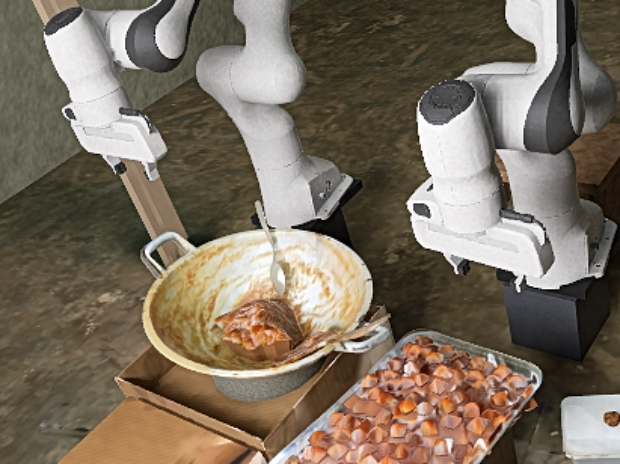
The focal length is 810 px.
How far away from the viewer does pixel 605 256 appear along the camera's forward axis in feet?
4.593

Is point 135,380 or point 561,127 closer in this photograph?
point 561,127

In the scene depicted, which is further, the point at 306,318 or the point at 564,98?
the point at 306,318

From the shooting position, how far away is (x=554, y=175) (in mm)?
1278

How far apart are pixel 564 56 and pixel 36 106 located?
6.901 ft

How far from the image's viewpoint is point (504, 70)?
4.090 feet

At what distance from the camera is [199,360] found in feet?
4.446

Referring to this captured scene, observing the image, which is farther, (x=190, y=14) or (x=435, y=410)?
(x=190, y=14)

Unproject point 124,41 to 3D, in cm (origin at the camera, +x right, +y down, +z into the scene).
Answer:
(-29.6, -30.6, 134.4)

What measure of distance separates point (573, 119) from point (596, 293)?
57.9 centimetres

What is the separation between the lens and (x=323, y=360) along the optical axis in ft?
4.607

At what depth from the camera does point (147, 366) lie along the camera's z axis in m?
1.464

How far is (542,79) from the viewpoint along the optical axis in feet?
3.171

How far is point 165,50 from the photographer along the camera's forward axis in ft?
4.369

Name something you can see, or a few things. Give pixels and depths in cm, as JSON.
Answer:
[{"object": "tray", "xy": [510, 360], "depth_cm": 115.6}]

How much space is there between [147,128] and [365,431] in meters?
0.616

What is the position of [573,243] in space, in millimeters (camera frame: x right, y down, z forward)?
(446, 19, 1345)

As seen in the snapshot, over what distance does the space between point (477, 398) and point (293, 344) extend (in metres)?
0.377
